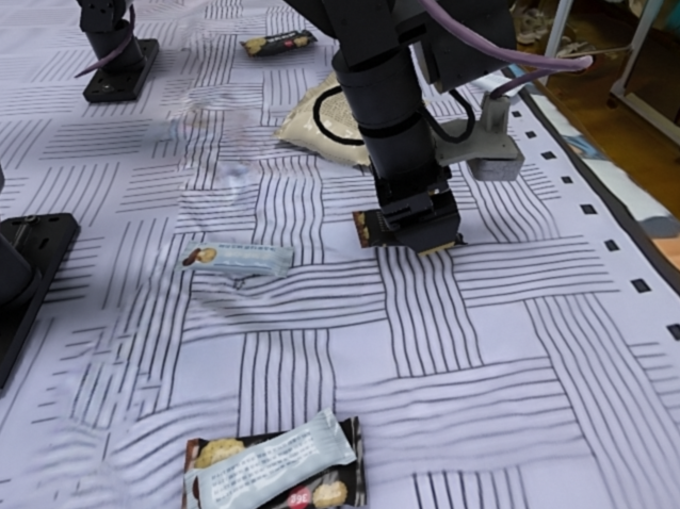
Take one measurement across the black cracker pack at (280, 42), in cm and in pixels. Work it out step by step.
Physical span ~ 12.2 cm
Opposite edges: (246, 50), (314, 36)
Apparent span = sqrt((314 - 246)**2 + (50 - 36)**2) = 69 px
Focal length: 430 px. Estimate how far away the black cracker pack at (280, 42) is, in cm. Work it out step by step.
Depth = focal length * physical span / apparent span = 430 * 12.2 / 69 = 76.0 cm
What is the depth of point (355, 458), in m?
0.290
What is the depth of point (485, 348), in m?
0.366
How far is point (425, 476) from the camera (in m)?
0.301
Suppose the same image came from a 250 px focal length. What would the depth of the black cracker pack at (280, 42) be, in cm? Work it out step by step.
Depth = focal length * physical span / apparent span = 250 * 12.2 / 69 = 44.2 cm
